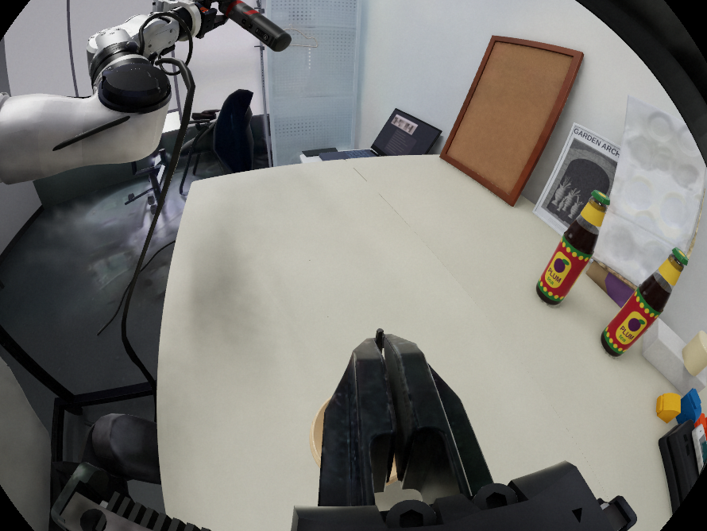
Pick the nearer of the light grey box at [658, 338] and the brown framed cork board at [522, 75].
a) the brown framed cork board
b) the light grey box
b) the light grey box
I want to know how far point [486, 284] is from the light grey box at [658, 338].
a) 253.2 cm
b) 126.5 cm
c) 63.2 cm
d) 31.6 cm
d) 31.6 cm
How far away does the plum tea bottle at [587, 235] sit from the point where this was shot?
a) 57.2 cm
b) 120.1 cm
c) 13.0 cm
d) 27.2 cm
d) 27.2 cm
